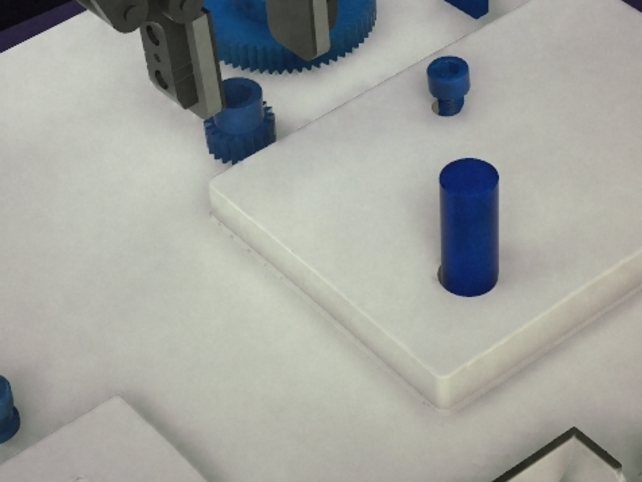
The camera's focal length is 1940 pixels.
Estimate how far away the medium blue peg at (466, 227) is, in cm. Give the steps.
True span ≈ 1.6 cm
Opposite edges: (439, 227), (498, 227)
Apparent span = 498 − 439 = 59 px
Depth = focal length × true span / apparent span = 1940 × 1.6 / 59 = 52.6 cm
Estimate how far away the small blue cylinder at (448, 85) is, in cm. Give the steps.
True span ≈ 1.8 cm
Opposite edges: (446, 56), (452, 116)
Apparent span = √((452 − 446)² + (116 − 56)²) = 60 px
Depth = focal length × true span / apparent span = 1940 × 1.8 / 60 = 58.2 cm
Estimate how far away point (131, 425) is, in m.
0.512
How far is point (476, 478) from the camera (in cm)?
50.2
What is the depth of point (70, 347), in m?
0.546
